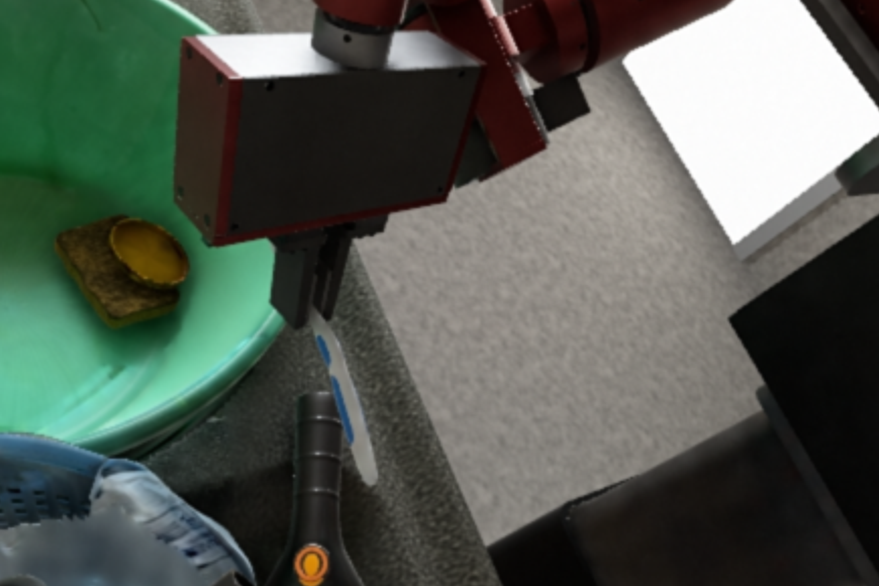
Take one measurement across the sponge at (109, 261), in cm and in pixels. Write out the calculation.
Physical size ≈ 10.7 cm
Edges: (85, 225), (148, 319)
Apparent size = √((148 - 85)² + (319 - 225)²) = 113 px
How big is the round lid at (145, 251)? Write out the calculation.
Physical size ≈ 7.8 cm
Edges: (113, 230), (185, 278)
Apparent size = √((185 - 113)² + (278 - 230)²) = 87 px
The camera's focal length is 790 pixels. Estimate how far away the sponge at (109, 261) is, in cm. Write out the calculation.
Distance = focal length × physical size / apparent size = 790 × 10.7 / 113 = 74.8 cm
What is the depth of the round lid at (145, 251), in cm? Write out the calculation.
Distance = focal length × physical size / apparent size = 790 × 7.8 / 87 = 70.8 cm
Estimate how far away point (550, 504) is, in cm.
176.0
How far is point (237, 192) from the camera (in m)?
0.36
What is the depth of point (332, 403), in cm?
58.4
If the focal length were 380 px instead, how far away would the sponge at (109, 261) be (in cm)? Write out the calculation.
Distance = focal length × physical size / apparent size = 380 × 10.7 / 113 = 36.0 cm
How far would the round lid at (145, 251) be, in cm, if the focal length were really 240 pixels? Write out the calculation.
Distance = focal length × physical size / apparent size = 240 × 7.8 / 87 = 21.5 cm
